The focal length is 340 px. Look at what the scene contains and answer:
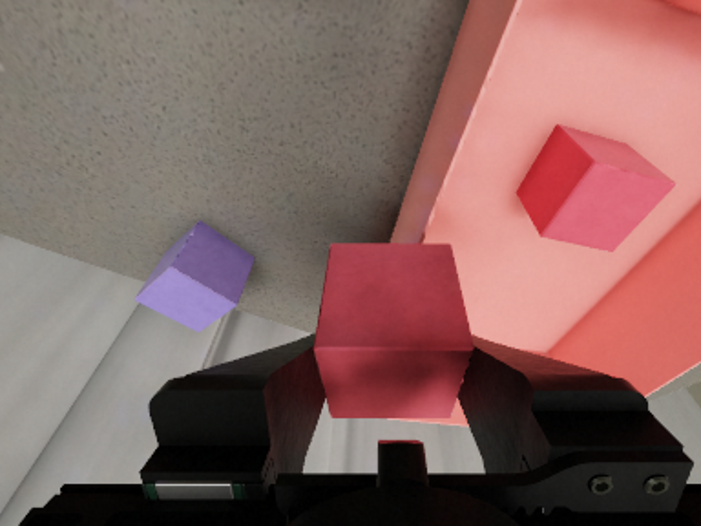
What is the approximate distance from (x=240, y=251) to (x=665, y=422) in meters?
0.982

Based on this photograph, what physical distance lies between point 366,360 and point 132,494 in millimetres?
71

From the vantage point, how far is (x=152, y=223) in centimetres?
30.7

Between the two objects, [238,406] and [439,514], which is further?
[238,406]

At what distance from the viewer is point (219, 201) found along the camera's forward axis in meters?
0.287

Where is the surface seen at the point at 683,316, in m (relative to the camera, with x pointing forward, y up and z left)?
(0.250, -0.043, -0.267)

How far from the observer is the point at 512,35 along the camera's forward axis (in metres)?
0.189

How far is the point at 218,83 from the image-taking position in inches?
8.88

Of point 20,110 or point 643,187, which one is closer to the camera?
point 643,187

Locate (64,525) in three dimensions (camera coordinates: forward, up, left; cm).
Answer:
(8.8, -6.2, 6.7)

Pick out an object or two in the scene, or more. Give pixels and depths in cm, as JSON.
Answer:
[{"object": "purple block", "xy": [219, 271], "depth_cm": 28.8}, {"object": "red block", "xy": [382, 355], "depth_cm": 11.8}]

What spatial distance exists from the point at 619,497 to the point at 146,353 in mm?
351

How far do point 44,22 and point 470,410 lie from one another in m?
0.300

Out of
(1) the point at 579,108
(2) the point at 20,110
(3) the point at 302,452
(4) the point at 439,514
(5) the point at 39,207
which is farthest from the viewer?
(5) the point at 39,207

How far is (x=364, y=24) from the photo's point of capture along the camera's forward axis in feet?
0.645

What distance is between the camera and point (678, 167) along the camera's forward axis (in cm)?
23.2

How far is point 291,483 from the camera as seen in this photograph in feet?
0.252

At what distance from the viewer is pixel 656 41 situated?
0.602ft
